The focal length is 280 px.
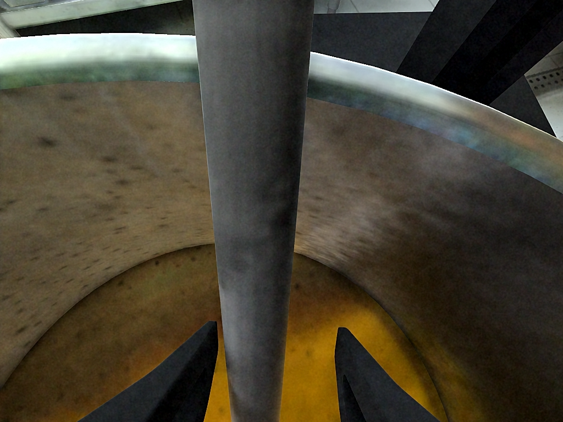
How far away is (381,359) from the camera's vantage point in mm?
237

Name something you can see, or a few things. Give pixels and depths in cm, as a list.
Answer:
- long ladle (253, 85): 4.8 cm

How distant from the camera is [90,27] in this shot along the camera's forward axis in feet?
2.879

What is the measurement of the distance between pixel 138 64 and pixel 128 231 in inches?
5.16

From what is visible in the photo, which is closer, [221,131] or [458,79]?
[221,131]

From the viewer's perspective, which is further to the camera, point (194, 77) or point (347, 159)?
point (347, 159)

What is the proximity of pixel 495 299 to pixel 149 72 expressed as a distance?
0.530 feet

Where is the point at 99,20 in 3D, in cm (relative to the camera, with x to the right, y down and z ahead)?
(-57.2, -60.0, 89.0)

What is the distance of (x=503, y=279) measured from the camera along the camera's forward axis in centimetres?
11.6

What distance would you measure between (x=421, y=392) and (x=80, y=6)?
3.241ft

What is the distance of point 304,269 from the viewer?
0.255 metres

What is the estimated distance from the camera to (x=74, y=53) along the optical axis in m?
0.070

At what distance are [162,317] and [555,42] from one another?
55.7cm

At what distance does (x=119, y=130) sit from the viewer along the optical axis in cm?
9.1

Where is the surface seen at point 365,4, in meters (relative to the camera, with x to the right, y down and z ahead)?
(0.306, -0.749, 1.028)

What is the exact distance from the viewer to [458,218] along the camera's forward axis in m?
0.105

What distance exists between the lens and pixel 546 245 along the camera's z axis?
3.55 inches

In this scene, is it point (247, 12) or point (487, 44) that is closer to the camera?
point (247, 12)
